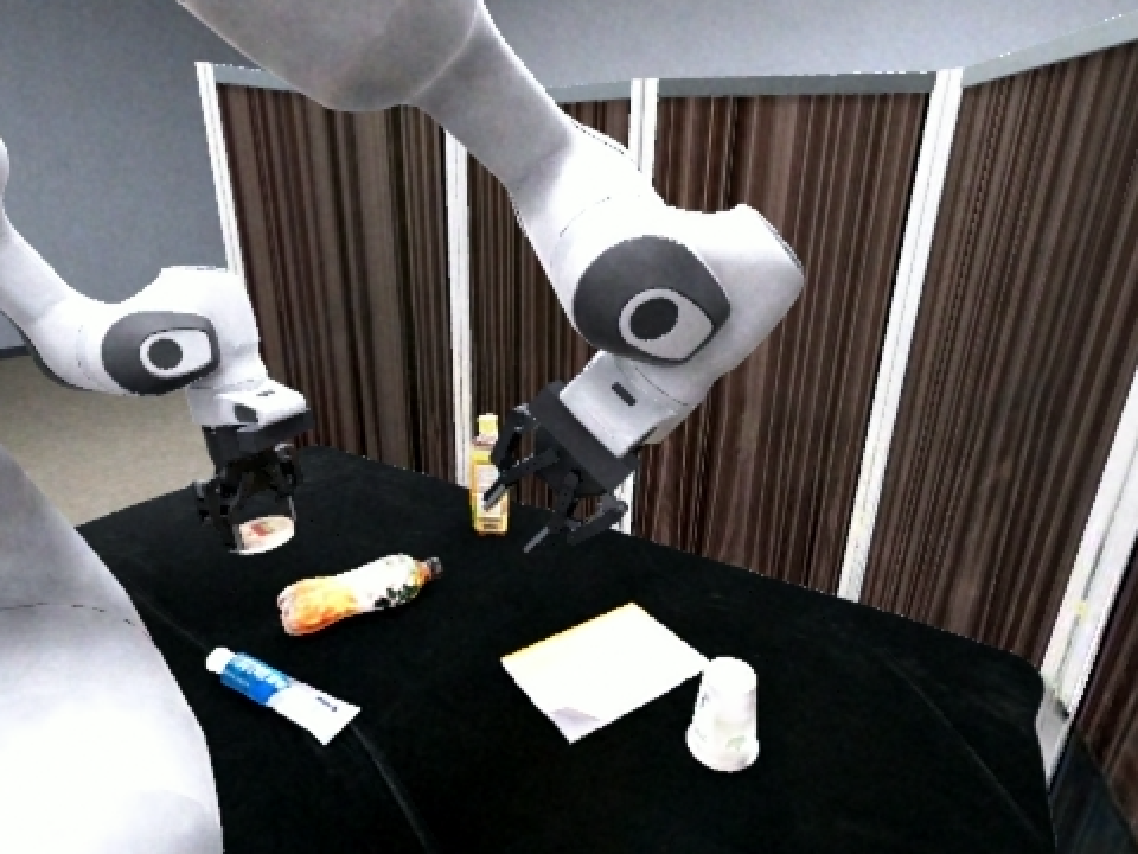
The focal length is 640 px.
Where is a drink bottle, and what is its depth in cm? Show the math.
Position in the image: (337, 601)
Edge pixels: (282, 614), (428, 567)
Apparent size = √((428 - 282)² + (614 - 567)²) = 153 px
Physical size ≈ 19.3 cm
Distance = focal length × physical size / apparent size = 640 × 19.3 / 153 = 80.7 cm
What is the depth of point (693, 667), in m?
0.78
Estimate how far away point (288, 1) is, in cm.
22.6
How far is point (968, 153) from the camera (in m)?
1.00
